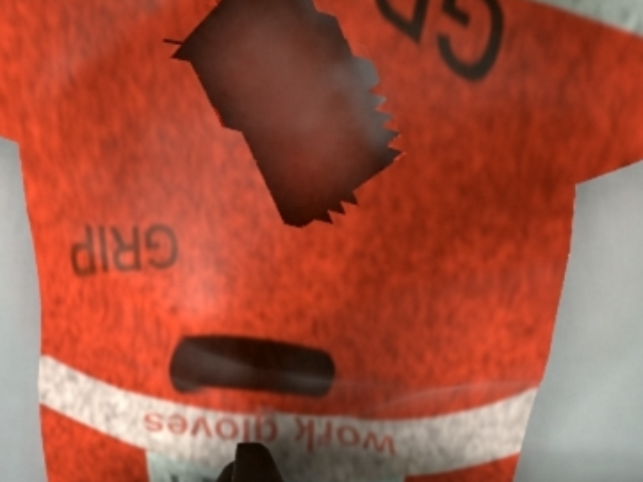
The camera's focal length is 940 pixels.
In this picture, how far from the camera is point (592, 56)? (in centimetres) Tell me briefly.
The estimated depth of point (592, 56) from the camera is 6.7 centimetres.
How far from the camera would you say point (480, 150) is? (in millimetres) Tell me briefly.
From the viewpoint of this photo, point (480, 150) is 74 millimetres away.
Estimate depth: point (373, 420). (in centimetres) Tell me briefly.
From the viewpoint of this photo, point (373, 420) is 10.1 centimetres away.
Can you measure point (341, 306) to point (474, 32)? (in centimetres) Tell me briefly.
In the real scene, point (341, 306) and point (474, 32) are separated by 2.8 centimetres, point to point.
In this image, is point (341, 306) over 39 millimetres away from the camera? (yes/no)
Yes.
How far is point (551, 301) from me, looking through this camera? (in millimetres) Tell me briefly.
Seen from the camera, point (551, 301) lies at a depth of 85 millimetres.
